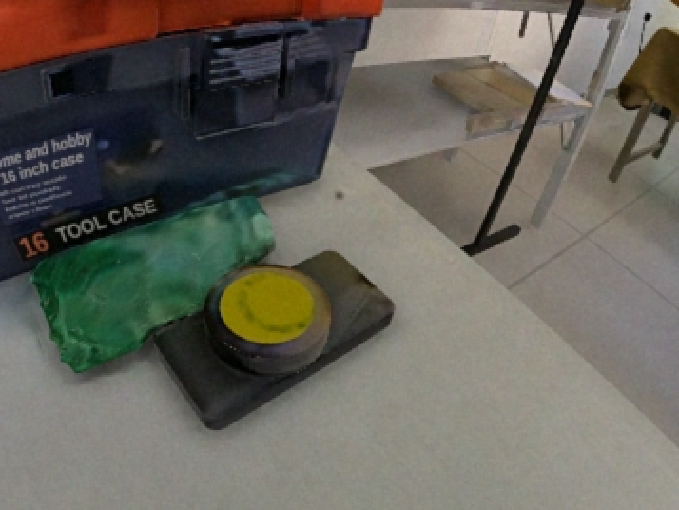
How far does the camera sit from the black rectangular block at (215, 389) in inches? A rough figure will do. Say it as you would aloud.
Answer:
Ten inches.
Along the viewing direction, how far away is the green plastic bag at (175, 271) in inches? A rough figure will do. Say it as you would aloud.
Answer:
Eleven inches.
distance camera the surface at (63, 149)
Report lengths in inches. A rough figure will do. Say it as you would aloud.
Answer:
Ten inches.
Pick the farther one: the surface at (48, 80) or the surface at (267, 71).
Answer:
The surface at (267, 71).
